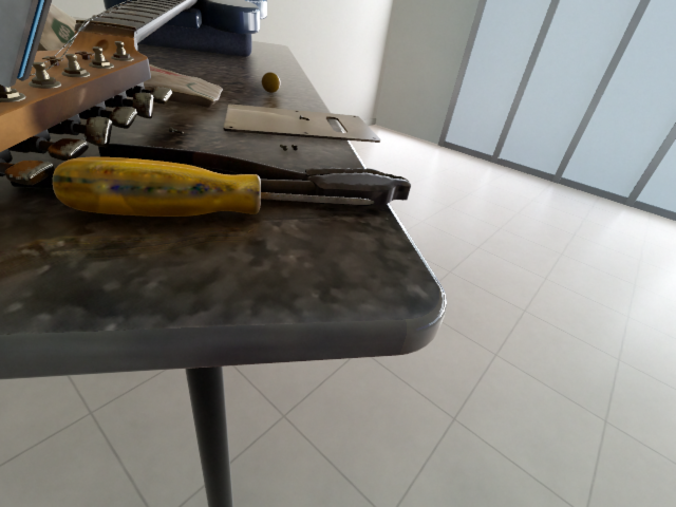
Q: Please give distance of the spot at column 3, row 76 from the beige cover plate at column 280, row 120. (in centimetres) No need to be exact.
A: 23 cm
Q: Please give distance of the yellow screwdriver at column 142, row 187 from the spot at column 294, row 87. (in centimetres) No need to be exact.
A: 41 cm
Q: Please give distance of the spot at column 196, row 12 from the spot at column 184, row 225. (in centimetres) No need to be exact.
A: 60 cm
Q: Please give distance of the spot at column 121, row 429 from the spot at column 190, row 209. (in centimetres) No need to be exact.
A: 89 cm
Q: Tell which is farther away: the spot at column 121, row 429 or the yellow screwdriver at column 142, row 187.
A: the spot at column 121, row 429
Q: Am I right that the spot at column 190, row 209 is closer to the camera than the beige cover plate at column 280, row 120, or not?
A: yes
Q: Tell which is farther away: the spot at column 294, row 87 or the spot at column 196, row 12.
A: the spot at column 196, row 12
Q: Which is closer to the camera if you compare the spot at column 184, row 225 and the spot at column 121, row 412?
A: the spot at column 184, row 225
